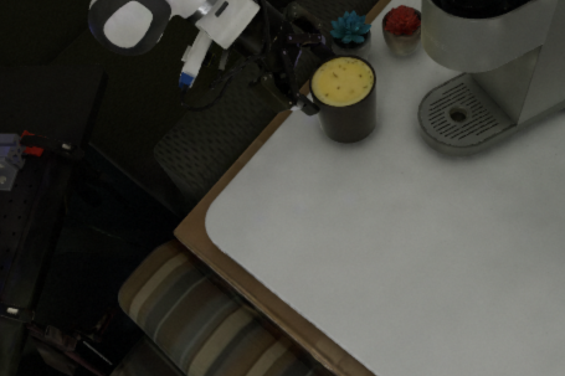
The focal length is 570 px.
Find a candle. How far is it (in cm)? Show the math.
Position in the image: (332, 81)
Opposite edges: (343, 54), (343, 143)
Span in the image = 143 - 54 = 89 px
Actual span ~ 12.7 cm
Distance = focal length * actual span / span in the image = 570 * 12.7 / 89 = 81.3 cm
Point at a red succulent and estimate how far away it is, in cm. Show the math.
Position in the image: (400, 31)
Opposite edges: (401, 4), (401, 55)
Span in the image = 55 - 4 = 51 px
Actual span ~ 7.7 cm
Distance = focal length * actual span / span in the image = 570 * 7.7 / 51 = 86.1 cm
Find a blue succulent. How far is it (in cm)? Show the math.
Position in the image: (357, 42)
Opposite edges: (331, 30), (371, 37)
Span in the image = sqrt((371 - 331)**2 + (37 - 30)**2) = 41 px
Actual span ~ 5.9 cm
Distance = focal length * actual span / span in the image = 570 * 5.9 / 41 = 82.0 cm
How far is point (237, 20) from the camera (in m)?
0.642
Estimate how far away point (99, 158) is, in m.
1.785
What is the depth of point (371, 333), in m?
0.691
